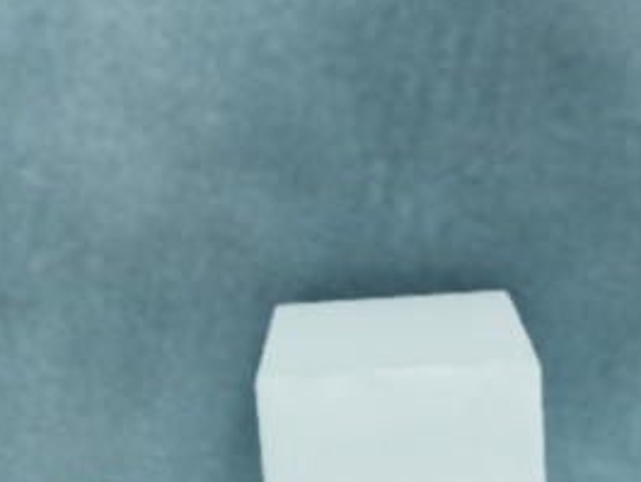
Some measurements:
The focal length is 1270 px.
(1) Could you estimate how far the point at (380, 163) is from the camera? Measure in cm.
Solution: About 19.2 cm
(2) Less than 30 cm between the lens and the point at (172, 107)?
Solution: Yep
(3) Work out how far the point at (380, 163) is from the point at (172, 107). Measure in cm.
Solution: About 3.2 cm
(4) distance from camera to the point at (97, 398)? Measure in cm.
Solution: About 20.1 cm
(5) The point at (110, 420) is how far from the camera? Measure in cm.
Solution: About 20.1 cm
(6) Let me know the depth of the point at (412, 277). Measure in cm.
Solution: About 19.5 cm
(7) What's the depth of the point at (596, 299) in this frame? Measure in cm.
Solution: About 19.5 cm
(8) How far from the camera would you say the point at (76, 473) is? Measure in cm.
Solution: About 20.3 cm
